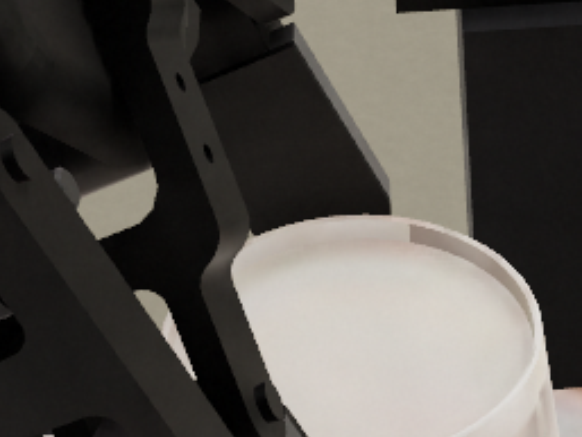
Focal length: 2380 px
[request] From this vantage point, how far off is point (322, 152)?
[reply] 37 centimeters.
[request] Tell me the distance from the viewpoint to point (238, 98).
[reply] 36 centimeters.
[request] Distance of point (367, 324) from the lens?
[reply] 34 centimeters.
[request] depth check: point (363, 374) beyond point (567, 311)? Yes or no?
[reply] No.
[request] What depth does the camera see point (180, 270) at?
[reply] 28 centimeters.
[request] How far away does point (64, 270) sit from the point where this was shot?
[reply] 24 centimeters.
